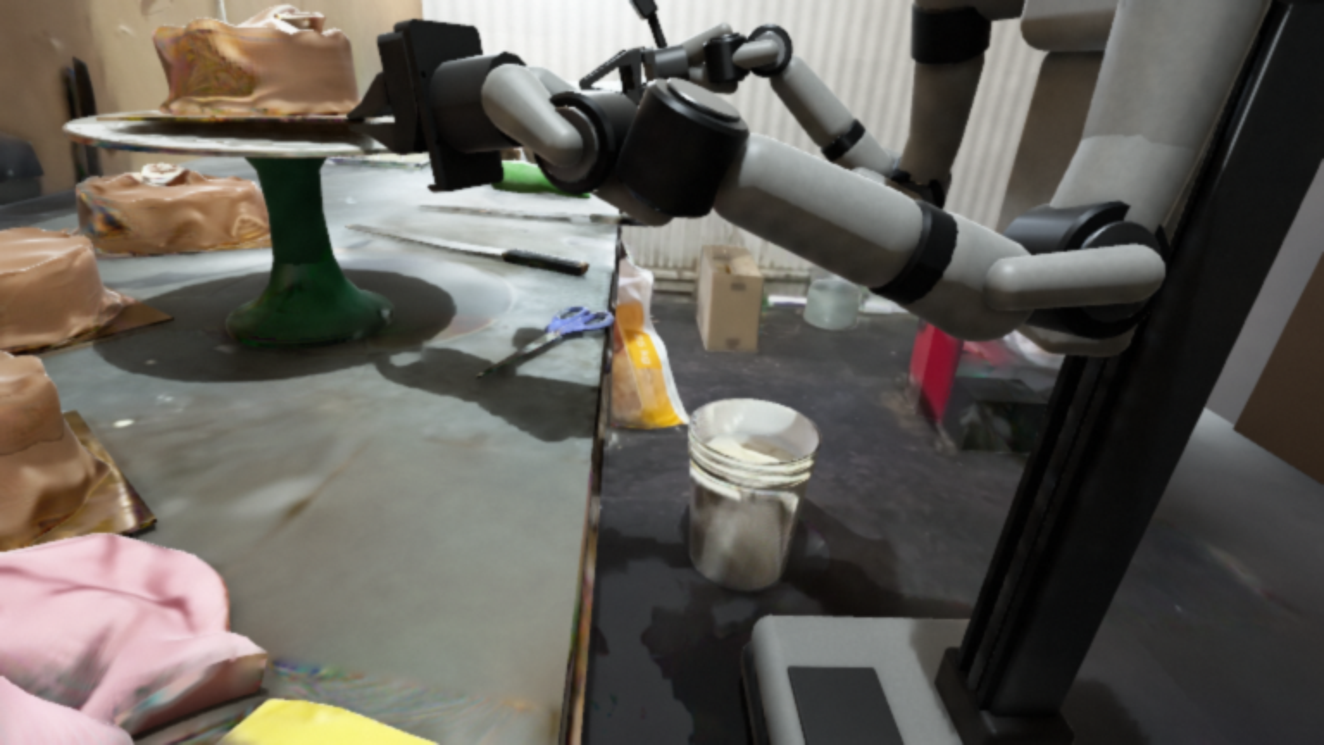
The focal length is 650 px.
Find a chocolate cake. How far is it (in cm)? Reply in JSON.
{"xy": [274, 47], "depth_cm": 46.4}
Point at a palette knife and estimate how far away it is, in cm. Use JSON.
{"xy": [576, 266], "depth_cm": 77.3}
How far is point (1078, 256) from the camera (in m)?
0.392
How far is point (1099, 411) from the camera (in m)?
0.734
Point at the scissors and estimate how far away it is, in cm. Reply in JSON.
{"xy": [580, 321], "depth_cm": 62.8}
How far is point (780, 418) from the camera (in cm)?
160.8
